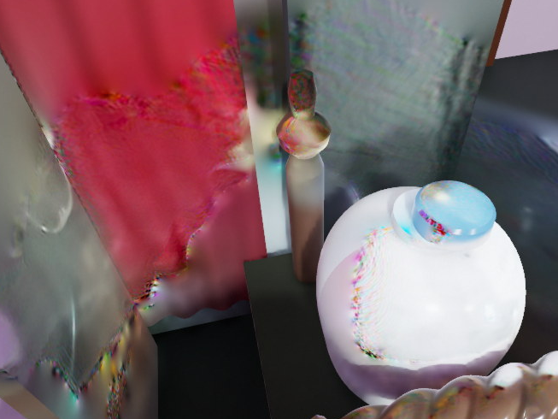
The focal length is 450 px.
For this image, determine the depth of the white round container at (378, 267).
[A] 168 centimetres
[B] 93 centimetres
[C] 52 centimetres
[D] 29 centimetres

C

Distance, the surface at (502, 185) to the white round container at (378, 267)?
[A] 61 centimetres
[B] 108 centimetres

B

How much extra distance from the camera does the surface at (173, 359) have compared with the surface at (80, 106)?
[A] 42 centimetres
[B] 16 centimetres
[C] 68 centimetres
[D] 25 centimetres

A

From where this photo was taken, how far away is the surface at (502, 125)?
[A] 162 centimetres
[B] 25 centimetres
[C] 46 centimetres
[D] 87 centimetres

A

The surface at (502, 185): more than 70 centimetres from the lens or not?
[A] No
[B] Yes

B

